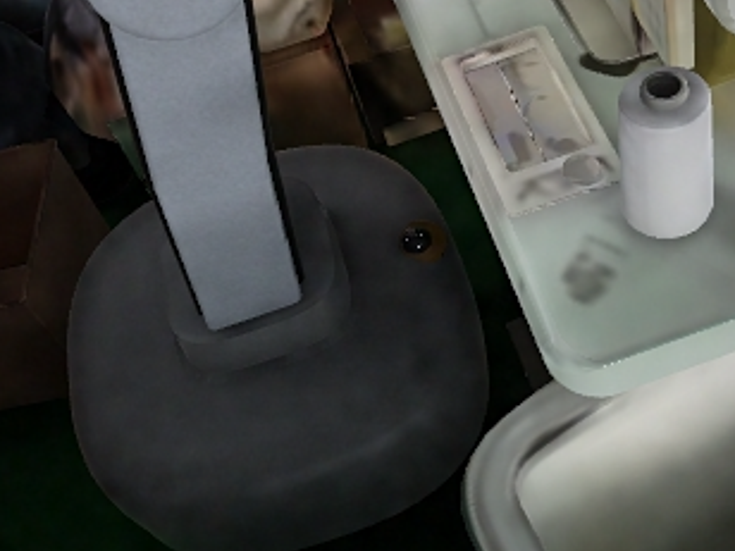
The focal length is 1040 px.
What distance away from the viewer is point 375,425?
1.237 metres

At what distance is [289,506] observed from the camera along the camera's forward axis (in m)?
1.259

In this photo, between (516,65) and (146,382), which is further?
(146,382)

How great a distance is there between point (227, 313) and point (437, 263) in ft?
0.939

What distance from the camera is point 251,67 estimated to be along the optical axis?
0.973 meters

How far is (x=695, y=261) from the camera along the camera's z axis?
0.689 metres

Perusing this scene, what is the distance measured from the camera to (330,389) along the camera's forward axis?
4.139 ft

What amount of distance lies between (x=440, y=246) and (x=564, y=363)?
2.252 ft

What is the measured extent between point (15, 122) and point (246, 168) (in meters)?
0.809

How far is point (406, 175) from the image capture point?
1.464 metres

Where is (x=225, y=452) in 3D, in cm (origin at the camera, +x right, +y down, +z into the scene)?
(-17.1, 21.2, 125.0)

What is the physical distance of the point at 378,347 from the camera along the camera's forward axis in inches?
50.45

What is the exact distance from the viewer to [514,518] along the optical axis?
30.55 inches

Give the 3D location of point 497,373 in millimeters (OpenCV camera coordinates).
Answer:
(193, 145, 1536)

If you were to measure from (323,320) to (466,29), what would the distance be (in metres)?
0.497

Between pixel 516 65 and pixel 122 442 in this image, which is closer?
pixel 516 65
